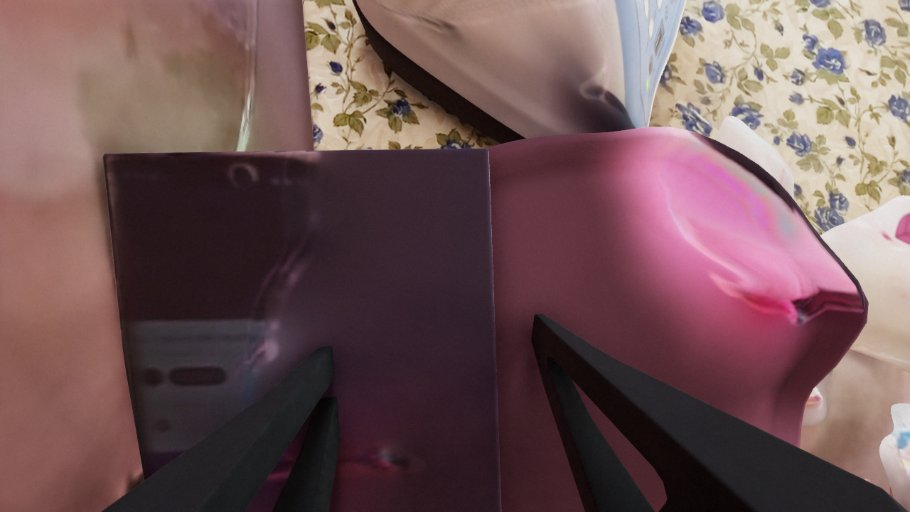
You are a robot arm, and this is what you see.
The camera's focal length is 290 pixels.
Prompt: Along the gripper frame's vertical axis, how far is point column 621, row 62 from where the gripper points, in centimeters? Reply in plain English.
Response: The up/down move of the end effector in its own frame that lines it up with point column 621, row 62 is 9.0 cm up.

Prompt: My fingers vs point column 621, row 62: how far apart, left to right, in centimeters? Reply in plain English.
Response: Seen from the wrist camera, point column 621, row 62 is offset from the fingertips by 10.2 cm to the right.

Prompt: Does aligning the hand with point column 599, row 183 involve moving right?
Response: Yes.

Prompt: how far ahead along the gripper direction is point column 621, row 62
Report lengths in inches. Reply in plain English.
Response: The gripper's remaining advance to be level with point column 621, row 62 is 3.8 in.

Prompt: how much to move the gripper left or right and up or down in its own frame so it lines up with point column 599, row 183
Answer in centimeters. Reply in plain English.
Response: Aligning the claw with point column 599, row 183 in the tool frame takes 7.5 cm to the right and 4.1 cm up.

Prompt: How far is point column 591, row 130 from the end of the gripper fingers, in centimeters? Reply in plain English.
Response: Measured from the fingertips, point column 591, row 130 is 15.1 cm away.

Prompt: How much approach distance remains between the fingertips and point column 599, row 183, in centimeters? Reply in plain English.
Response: The forward offset of point column 599, row 183 from the gripper's fingertips along the gripper's axis is 4.5 cm.

